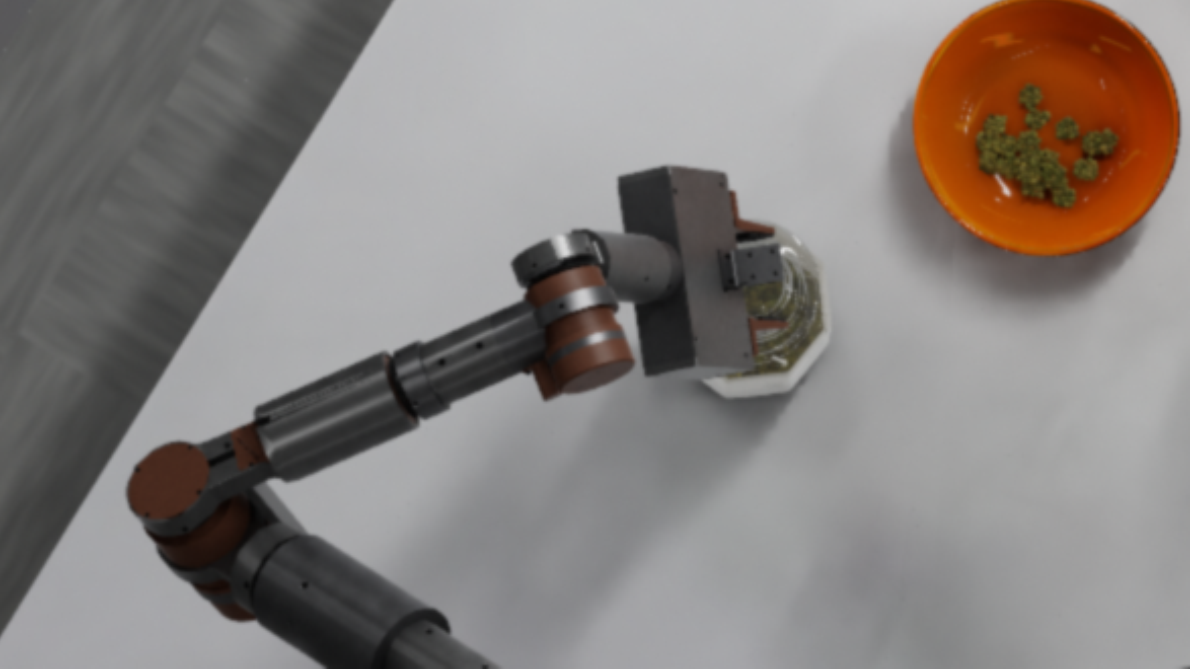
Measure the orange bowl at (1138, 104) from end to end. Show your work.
Real span ≈ 20.2 cm
Endpoints: (952, 30), (1141, 218)
Span in the image = √((1141 − 952)² + (218 − 30)²) = 267 px
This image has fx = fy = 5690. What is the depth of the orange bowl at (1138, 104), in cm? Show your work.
Depth = focal length × real span ÷ span in the image = 5690 × 20.2 ÷ 267 = 430.5 cm
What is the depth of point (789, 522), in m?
4.317
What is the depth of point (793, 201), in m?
4.352
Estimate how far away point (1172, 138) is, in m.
4.292
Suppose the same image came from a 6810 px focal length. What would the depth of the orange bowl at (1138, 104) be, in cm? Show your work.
Depth = focal length × real span ÷ span in the image = 6810 × 20.2 ÷ 267 = 515.2 cm
